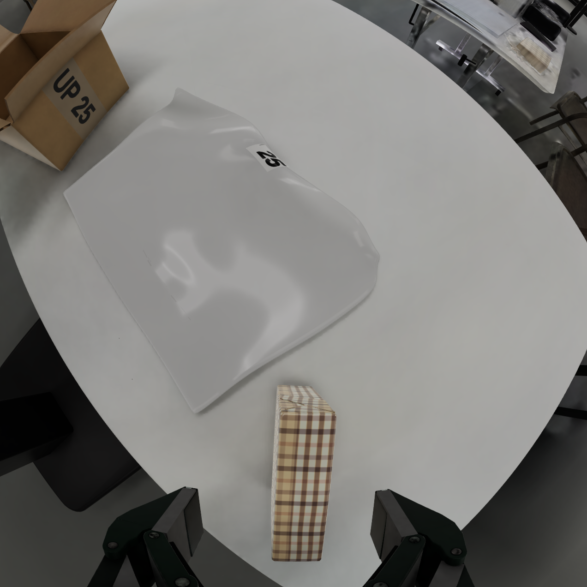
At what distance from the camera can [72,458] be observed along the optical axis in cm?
68.4

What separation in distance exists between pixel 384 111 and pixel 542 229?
0.816 feet

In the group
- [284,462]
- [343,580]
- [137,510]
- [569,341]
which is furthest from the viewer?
[569,341]

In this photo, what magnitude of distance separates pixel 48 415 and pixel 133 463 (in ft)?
0.955

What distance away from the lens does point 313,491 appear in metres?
0.141

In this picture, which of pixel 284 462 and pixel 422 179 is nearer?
pixel 284 462

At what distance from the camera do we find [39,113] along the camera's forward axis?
0.622 ft

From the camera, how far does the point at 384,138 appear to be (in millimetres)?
293

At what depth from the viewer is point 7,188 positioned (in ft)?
0.845

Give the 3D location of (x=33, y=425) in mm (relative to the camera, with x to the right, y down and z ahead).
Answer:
(-689, 351, 552)

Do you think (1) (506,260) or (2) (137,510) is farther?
(1) (506,260)

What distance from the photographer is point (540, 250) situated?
28.9 centimetres

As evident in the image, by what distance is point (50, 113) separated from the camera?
202 mm

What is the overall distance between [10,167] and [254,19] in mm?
403

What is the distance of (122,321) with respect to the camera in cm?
24.7

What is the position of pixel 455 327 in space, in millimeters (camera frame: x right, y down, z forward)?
(156, 33, 266)

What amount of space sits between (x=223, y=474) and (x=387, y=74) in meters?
0.486
